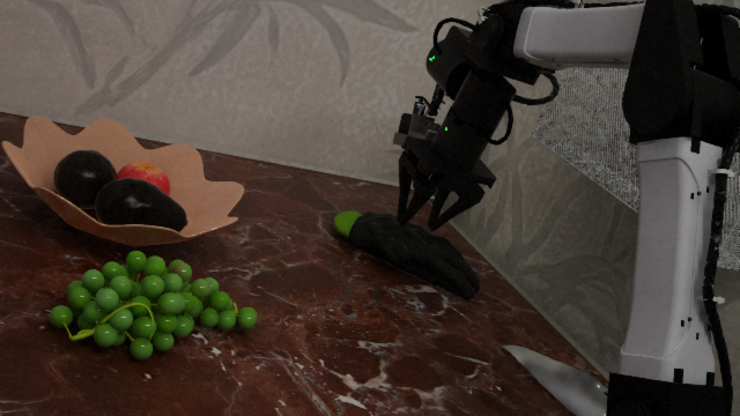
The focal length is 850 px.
How much distance lies between the spot at pixel 576,313 and the silver metal utensil near 574,383, point to point?
A. 277 mm B. 144 mm
A
Ranking the spot at pixel 52,269 and the silver metal utensil near 574,383 by distance from the camera, which comes out farther?
A. the spot at pixel 52,269 B. the silver metal utensil near 574,383
B
Find the depth of the spot at pixel 563,406.
A. 2858 mm B. 4992 mm C. 1636 mm D. 936 mm
D
The spot at pixel 120,303 vs the spot at pixel 253,169: is the first one nearer the camera?
A. Yes B. No
A
Find the depth of the spot at pixel 481,311.
A. 2281 mm B. 1080 mm
B
